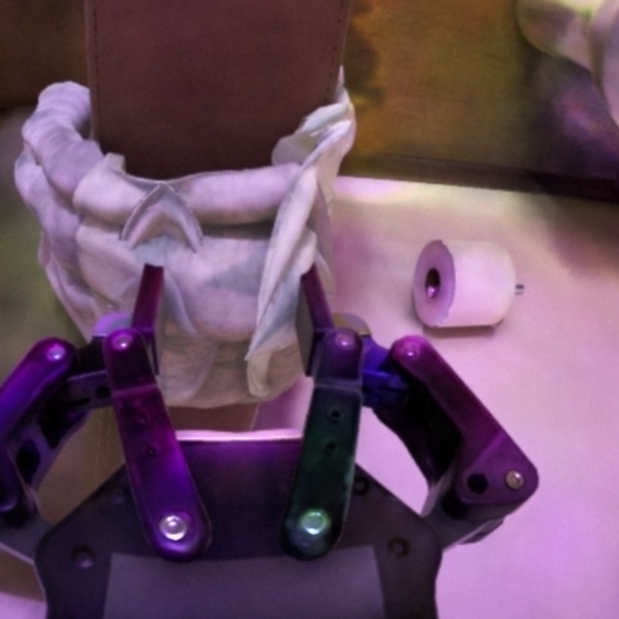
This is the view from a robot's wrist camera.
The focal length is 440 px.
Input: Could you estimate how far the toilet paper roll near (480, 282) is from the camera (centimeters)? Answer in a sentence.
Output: That's 54.7 cm.
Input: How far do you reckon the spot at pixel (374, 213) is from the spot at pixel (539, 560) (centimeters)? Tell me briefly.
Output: approx 63.2 cm
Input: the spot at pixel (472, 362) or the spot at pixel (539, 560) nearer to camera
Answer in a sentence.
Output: The spot at pixel (539, 560) is the nearer one.
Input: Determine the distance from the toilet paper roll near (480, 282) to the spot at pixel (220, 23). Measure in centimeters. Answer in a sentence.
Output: It's about 49.7 cm.
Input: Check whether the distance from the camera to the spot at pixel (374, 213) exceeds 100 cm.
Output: No
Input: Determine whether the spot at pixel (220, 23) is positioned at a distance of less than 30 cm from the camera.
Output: Yes
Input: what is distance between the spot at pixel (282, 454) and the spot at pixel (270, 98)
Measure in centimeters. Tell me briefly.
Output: Just about 12.3 cm.
